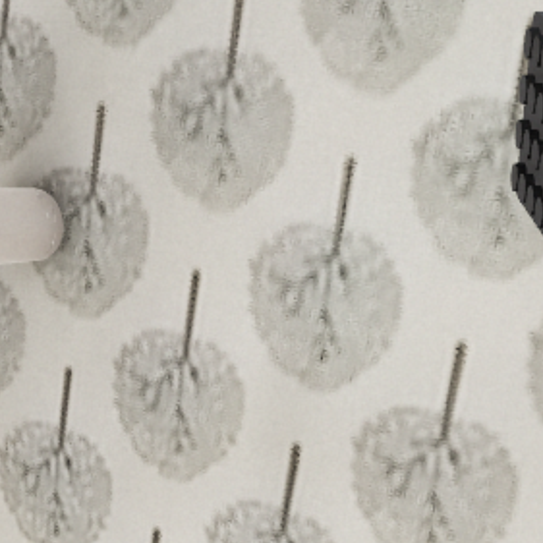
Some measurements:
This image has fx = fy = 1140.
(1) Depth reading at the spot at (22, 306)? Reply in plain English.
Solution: The spot at (22, 306) appears at a camera distance of 15.7 inches.
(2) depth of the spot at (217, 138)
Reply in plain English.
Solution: Relative to the camera, the spot at (217, 138) sits at a depth of 14.1 inches.
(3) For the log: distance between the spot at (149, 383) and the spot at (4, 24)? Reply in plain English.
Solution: The actual distance between the spot at (149, 383) and the spot at (4, 24) is close to 5.1 inches.
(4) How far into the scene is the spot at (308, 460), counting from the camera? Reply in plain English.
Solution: The z-distance from the camera to the spot at (308, 460) is 13.8 inches.
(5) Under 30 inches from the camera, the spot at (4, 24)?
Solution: yes
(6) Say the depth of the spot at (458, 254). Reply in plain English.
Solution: Along the camera's viewing axis, the spot at (458, 254) is 12.8 inches out.
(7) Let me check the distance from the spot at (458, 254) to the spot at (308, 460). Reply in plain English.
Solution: Measured in 3D, the distance from the spot at (458, 254) to the spot at (308, 460) is 3.1 inches.
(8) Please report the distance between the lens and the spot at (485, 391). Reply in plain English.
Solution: In camera coordinates, the spot at (485, 391) has a depth of 12.7 inches.
